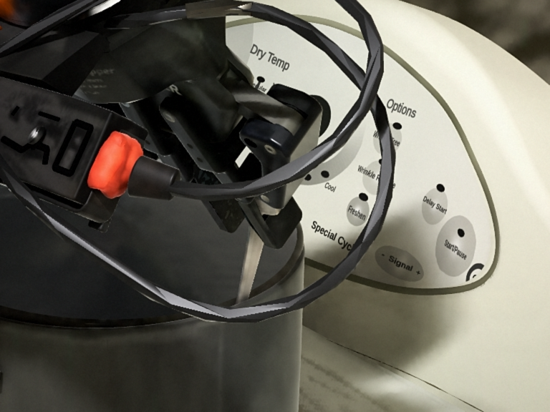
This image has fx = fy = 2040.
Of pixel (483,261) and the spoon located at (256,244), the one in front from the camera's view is the spoon located at (256,244).
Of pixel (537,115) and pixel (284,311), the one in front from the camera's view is pixel (284,311).
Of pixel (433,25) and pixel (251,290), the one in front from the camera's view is pixel (251,290).
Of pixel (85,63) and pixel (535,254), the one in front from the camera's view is pixel (85,63).
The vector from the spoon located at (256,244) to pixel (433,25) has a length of 30.1 cm.
